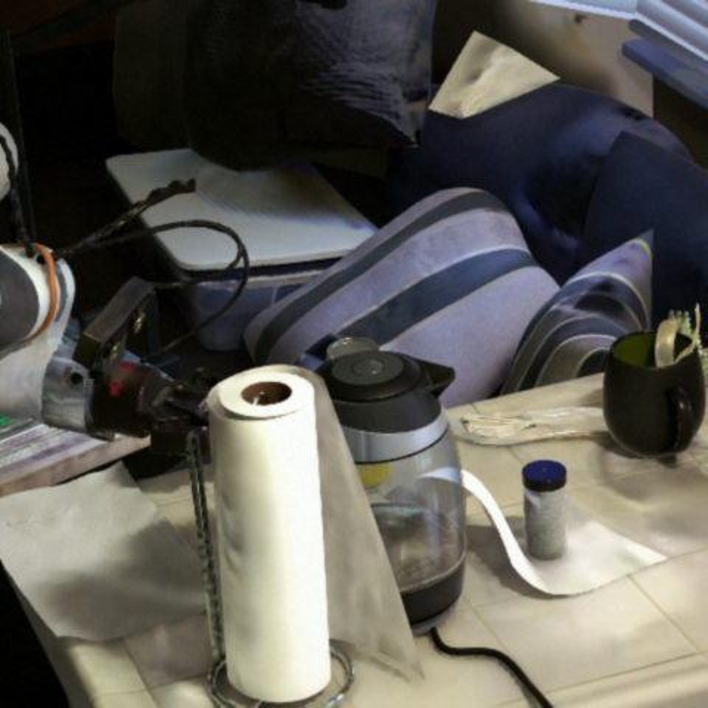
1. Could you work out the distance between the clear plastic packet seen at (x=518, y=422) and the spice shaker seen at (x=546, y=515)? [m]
0.26
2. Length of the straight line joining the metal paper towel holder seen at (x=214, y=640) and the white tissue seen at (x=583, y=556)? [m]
0.37
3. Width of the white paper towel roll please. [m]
0.14
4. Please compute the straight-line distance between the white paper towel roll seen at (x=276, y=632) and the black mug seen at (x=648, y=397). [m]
0.53
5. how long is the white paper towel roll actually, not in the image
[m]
0.29
